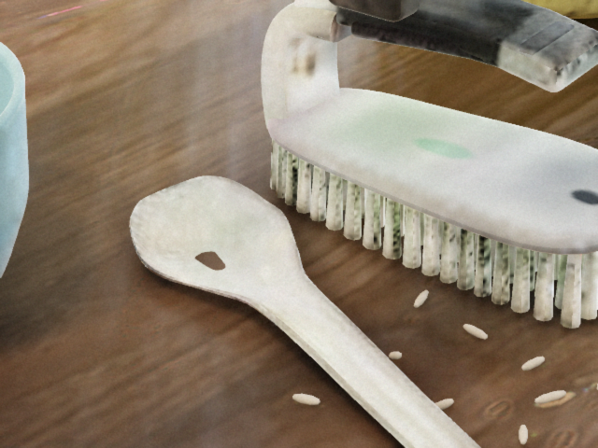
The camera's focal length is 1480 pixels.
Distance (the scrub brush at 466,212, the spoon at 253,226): 6.2 cm
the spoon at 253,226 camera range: 37.6 cm
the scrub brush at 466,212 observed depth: 34.0 cm
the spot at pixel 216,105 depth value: 44.5 cm
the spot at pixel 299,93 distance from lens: 38.3 cm
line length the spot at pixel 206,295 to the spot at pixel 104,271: 2.9 cm
